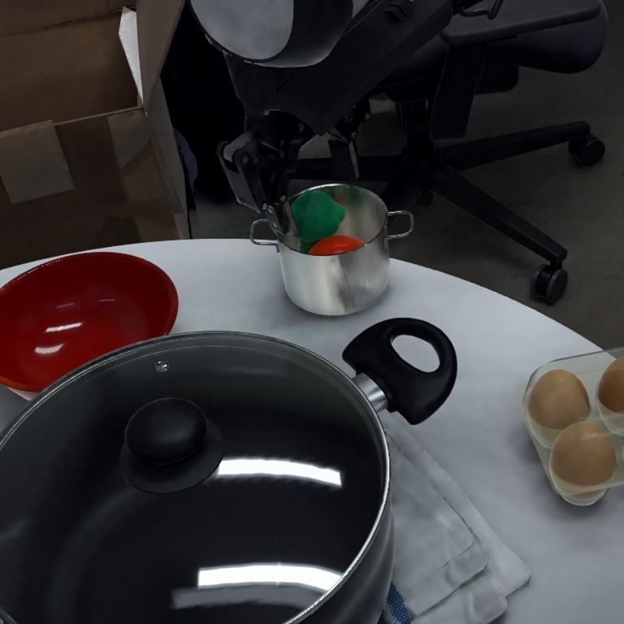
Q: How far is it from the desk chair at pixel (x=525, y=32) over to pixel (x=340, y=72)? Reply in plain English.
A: approx 0.89 m
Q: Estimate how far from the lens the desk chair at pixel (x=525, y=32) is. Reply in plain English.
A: Its depth is about 1.51 m.
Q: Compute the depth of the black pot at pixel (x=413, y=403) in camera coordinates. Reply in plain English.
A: Somewhere near 0.67 m.
